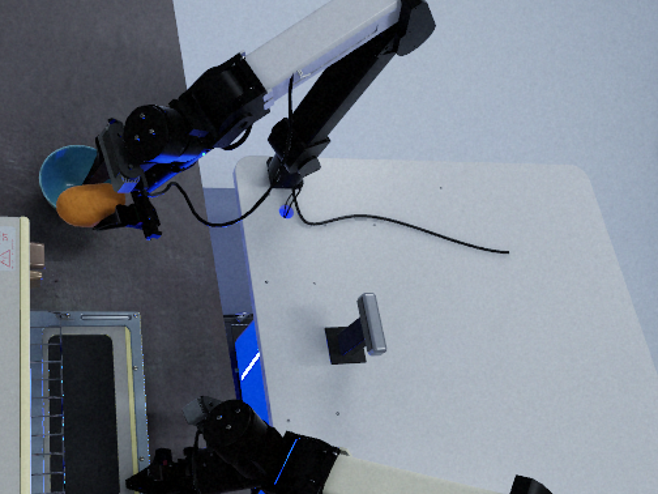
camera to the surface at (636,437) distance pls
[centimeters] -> 126
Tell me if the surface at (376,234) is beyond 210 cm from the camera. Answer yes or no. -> no
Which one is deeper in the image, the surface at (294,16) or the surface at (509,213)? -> surface at (294,16)
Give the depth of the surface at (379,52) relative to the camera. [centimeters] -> 93
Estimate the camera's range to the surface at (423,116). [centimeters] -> 246
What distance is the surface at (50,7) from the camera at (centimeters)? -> 118
